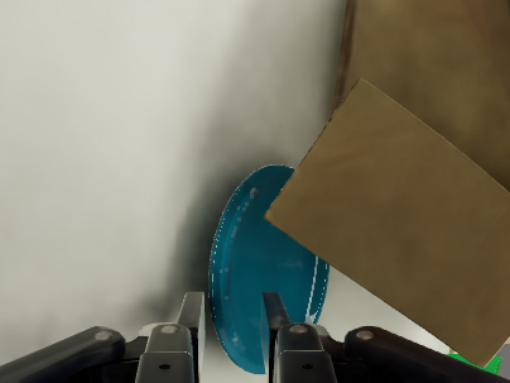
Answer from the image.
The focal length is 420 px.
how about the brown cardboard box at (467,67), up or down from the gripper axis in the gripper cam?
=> up
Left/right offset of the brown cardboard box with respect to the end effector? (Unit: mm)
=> right by 111 mm
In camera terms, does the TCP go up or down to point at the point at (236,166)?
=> up
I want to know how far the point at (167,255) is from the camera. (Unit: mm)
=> about 163 mm
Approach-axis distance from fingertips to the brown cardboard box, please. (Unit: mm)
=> about 22 mm
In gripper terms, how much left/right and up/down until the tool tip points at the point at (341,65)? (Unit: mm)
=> right by 61 mm, up by 112 mm
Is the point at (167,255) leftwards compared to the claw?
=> yes
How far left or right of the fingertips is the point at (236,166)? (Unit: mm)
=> right by 2 mm
